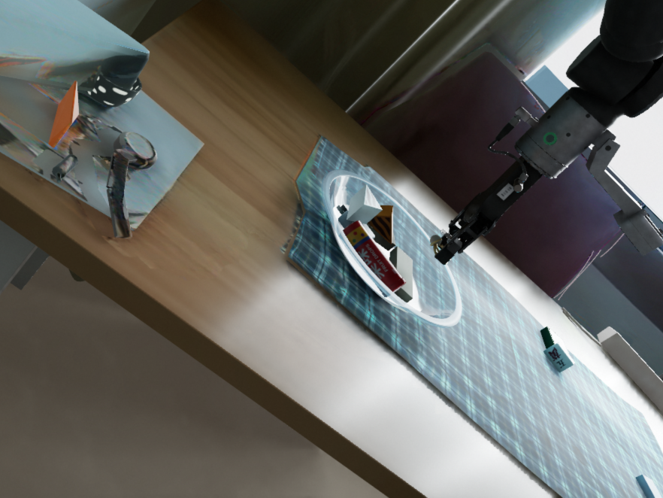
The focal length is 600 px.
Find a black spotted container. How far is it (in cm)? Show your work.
Position in the image: (113, 96)
Edge pixels: (93, 89), (137, 93)
Size in pixels = √((137 - 93)² + (93 - 89)²) = 44 px
Real size ≈ 3.9 cm
Distance from the camera = focal length · real size / size in pixels = 600 · 3.9 / 44 = 53.2 cm
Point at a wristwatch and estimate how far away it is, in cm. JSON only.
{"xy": [143, 154], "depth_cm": 51.0}
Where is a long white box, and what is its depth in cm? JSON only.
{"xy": [645, 378], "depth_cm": 117.5}
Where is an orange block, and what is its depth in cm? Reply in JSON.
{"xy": [69, 116], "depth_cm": 45.0}
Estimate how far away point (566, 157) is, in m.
0.629
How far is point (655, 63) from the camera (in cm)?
60.7
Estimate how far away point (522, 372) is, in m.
0.808
